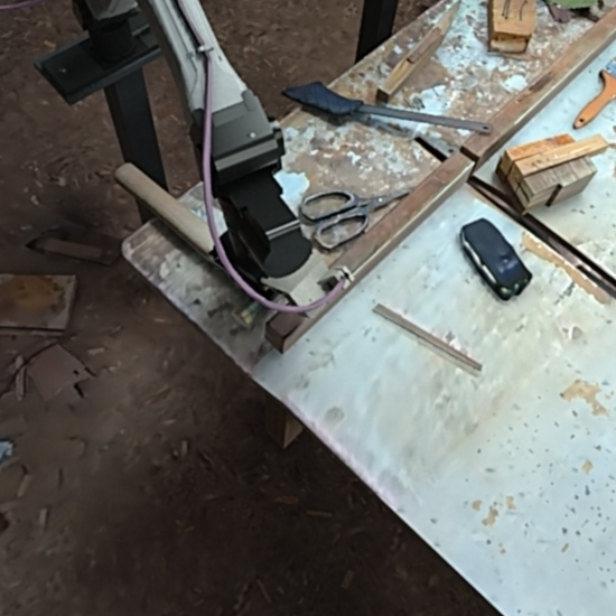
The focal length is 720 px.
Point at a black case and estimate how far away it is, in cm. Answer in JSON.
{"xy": [505, 262], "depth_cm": 97.9}
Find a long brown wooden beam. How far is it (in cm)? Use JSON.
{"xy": [365, 253], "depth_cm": 94.0}
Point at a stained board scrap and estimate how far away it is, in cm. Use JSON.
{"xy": [53, 298], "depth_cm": 170.4}
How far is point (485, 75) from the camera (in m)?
1.17
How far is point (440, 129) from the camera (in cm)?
110.9
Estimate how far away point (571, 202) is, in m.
1.06
